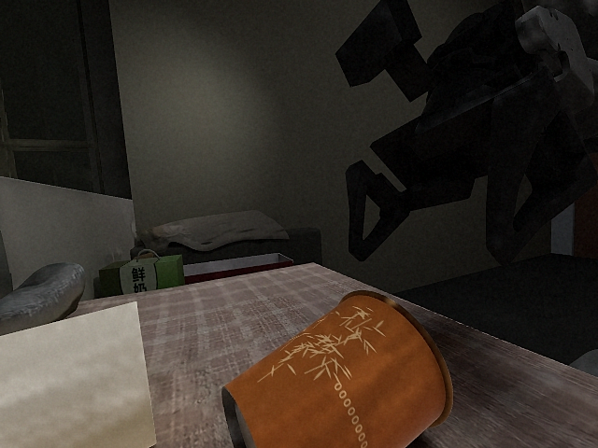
- Compared with the spot at pixel (496,323), is the spot at pixel (361,214) farther from the camera? Return a boolean.
- false
- Compared with the spot at pixel (393,252), is the spot at pixel (292,26) closer to the camera? Return a boolean.
- true
- Between the spot at pixel (151,315) and the spot at pixel (558,347), how much farther out is the latter?
- Roughly 0.75 m farther from the camera.
- Estimate depth: the spot at pixel (262,118).
- Somewhere near 1.34 m.
- In three-dimensional space, how far apart are the spot at pixel (496,323) and the spot at pixel (361,214)?
- The distance is about 1.54 m.
- How far would I have to move to get from the spot at pixel (393,252) to the spot at pixel (262,118) in a straight line?
- About 1.23 m apart.
